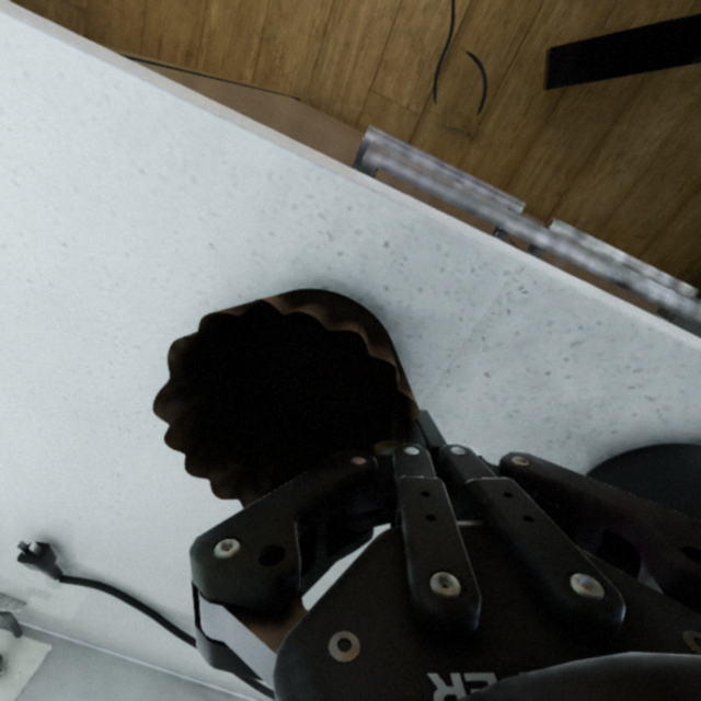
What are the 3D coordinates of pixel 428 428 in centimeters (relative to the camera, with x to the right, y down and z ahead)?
(3.0, 3.0, 14.7)

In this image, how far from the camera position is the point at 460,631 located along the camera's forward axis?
0.206 ft

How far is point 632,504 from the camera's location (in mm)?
99

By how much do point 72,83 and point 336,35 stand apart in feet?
3.046

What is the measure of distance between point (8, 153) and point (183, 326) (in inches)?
4.46

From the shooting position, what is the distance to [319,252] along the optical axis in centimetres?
19.0

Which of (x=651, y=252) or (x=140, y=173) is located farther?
(x=651, y=252)

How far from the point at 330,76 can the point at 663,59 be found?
0.681 meters

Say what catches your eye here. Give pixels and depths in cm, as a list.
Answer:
- metal bar handle [479, 209]: 23.5 cm

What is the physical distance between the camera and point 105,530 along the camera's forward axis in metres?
0.345

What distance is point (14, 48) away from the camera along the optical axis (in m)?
0.162

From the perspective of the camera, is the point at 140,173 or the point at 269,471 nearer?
the point at 140,173

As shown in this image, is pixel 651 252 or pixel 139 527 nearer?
pixel 139 527

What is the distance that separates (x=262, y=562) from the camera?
0.262ft

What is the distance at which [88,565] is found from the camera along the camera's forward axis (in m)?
0.383

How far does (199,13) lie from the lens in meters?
0.880

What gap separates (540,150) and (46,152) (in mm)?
1039

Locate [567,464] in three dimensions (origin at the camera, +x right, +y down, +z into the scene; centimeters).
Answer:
(13.5, 7.1, 23.7)
